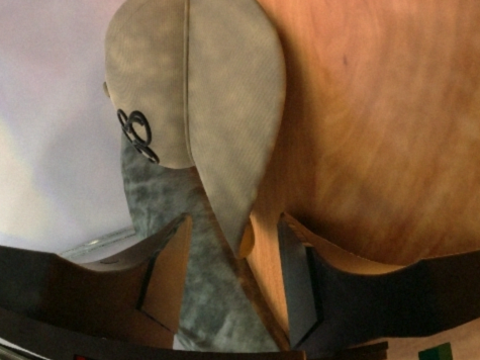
Along the gripper's pointing direction, the beige cap @ (202,108) lies ahead of the fingertips by 24 mm.
The spot at pixel (135,21) lies roughly 127 mm from the fingertips.
From the hand's current position, the beige cap @ (202,108) is to the left.
